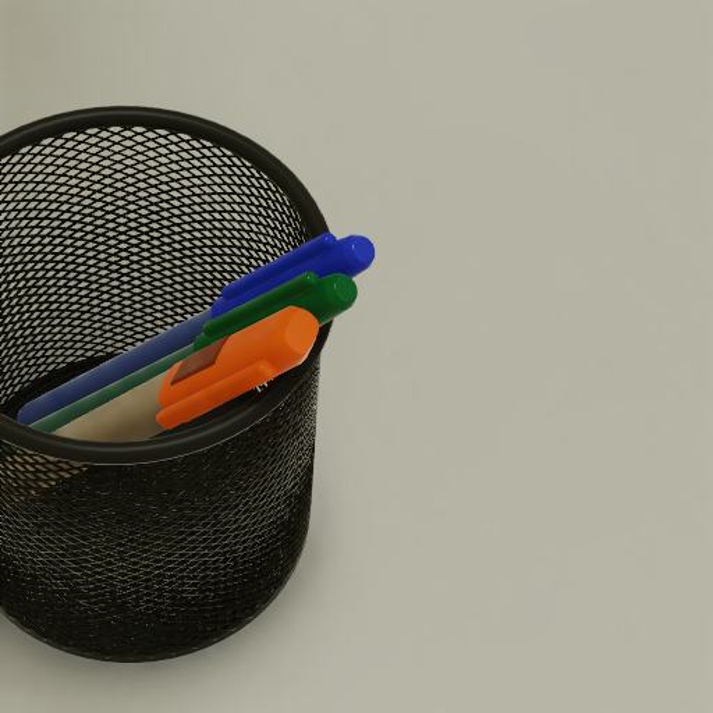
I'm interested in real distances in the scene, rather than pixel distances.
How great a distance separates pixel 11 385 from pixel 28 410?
0.01m

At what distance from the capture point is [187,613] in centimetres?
48.6

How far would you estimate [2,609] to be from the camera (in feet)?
1.65

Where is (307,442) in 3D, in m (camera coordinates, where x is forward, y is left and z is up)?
(0.476, 0.011, -0.019)

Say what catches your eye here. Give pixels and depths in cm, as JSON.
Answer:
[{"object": "highlighter", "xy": [212, 389], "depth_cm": 43.2}, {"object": "black mesh pen holder", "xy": [138, 580], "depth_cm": 46.8}]

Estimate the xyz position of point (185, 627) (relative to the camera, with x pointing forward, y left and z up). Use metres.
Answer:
(0.491, 0.039, -0.061)

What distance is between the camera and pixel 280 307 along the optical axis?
43.2 centimetres

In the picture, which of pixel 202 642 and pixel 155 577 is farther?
pixel 202 642

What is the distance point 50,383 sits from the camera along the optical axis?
541 mm

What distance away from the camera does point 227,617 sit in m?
0.50

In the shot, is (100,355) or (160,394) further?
(100,355)

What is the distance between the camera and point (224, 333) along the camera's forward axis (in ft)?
1.47

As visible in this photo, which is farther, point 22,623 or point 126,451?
point 22,623

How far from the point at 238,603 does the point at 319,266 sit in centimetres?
10.0

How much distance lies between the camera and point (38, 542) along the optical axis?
0.46m

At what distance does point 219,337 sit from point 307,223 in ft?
0.10

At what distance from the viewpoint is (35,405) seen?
0.52 m

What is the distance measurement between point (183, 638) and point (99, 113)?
12.4cm
